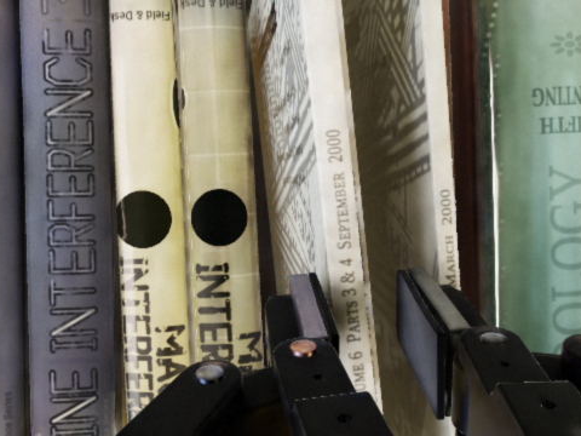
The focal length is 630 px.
[INFO] the cream book at (223, 224) distance to camera: 26 centimetres
[INFO] closer to camera (the spot at (124, 315) vs the spot at (564, 386)): the spot at (564, 386)
[INFO] the spot at (70, 76) depth: 25 centimetres
[INFO] est. distance the spot at (151, 245) to the spot at (35, 417): 8 centimetres
[INFO] distance from the cream book at (223, 224) to the spot at (124, 315): 6 centimetres
[INFO] the spot at (92, 396) camera distance: 26 centimetres
[INFO] estimated 3D distance, the spot at (564, 386) to the spot at (92, 396): 21 centimetres
[INFO] the spot at (294, 267) z-depth: 23 centimetres
